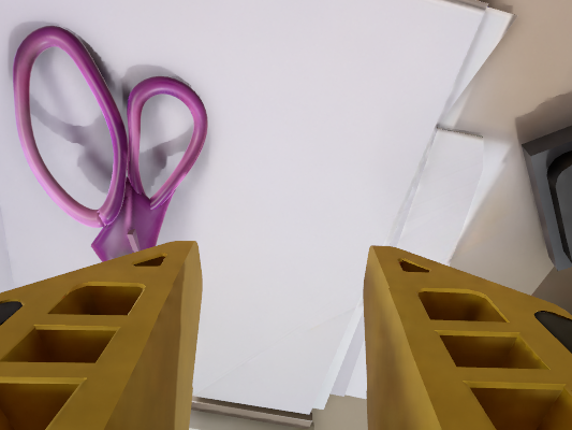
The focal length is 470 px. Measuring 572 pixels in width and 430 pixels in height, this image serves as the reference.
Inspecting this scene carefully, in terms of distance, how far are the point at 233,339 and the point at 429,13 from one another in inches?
8.99

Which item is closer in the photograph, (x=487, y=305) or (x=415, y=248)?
(x=487, y=305)

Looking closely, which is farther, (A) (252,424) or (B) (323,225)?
(A) (252,424)

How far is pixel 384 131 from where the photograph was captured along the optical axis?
0.746 ft

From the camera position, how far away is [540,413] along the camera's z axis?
0.055 m

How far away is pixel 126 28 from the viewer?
205 mm

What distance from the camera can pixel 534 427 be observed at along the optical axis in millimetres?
57

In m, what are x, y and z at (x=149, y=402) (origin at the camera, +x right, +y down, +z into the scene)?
(-0.017, 0.024, 0.060)

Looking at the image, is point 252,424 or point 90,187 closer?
point 90,187

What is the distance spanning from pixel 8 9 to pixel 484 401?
231 mm

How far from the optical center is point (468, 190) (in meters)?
0.250

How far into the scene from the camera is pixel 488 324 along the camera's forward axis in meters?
0.064

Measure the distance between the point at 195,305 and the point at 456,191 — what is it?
0.193 meters

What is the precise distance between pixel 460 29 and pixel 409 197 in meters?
0.087

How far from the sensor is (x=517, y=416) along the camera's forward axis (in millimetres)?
56

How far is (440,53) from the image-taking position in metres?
0.205

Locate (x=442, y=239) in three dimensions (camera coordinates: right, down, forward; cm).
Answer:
(9.0, 1.4, 26.9)
